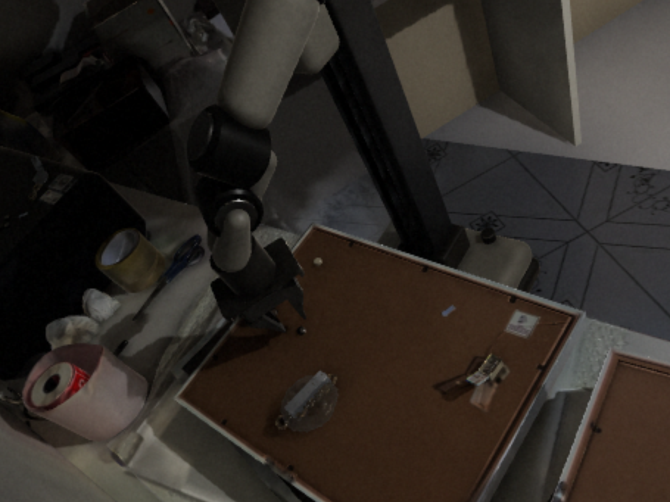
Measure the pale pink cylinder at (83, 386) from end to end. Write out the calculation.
Actual span ≈ 16.1 cm
Endpoints: (37, 363), (138, 414)
Span in the image = √((138 - 37)² + (414 - 363)²) = 113 px
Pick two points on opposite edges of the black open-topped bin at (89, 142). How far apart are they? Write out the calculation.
Actual span ≈ 26.0 cm
Endpoints: (60, 143), (156, 85)
Span in the image = √((156 - 60)² + (143 - 85)²) = 112 px
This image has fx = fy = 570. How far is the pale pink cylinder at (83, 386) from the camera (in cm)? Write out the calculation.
Depth = focal length × actual span / span in the image = 570 × 16.1 / 113 = 81.2 cm
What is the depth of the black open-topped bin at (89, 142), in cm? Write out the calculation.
Depth = focal length × actual span / span in the image = 570 × 26.0 / 112 = 132.3 cm
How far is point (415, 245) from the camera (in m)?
1.513
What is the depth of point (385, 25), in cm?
189.4
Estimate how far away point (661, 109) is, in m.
1.911
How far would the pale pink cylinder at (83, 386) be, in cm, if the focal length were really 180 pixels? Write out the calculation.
Depth = focal length × actual span / span in the image = 180 × 16.1 / 113 = 25.6 cm
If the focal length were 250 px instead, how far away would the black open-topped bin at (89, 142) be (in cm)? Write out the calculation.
Depth = focal length × actual span / span in the image = 250 × 26.0 / 112 = 58.0 cm
